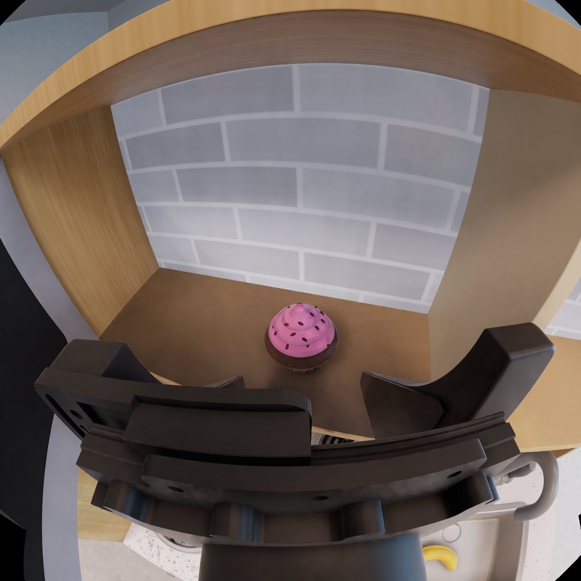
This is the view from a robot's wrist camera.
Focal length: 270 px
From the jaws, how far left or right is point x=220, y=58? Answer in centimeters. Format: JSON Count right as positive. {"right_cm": -3.7}
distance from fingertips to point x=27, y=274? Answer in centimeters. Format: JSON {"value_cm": 20.5}
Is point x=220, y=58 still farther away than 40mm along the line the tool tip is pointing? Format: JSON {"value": false}
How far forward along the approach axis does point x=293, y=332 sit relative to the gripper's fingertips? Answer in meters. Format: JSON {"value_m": 0.024}
